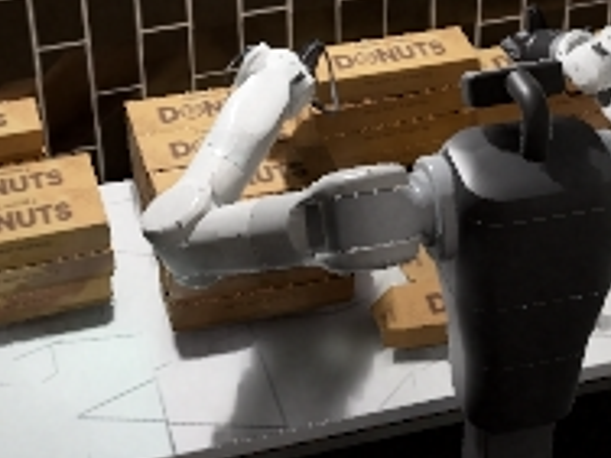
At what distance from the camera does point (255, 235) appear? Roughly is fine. 2.1 meters
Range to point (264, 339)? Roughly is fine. 2.6 meters
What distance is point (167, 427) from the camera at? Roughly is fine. 2.5 meters
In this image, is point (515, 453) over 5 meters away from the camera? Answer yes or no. No
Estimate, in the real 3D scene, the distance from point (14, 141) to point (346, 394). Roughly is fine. 0.6 meters
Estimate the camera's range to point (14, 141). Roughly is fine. 2.6 meters
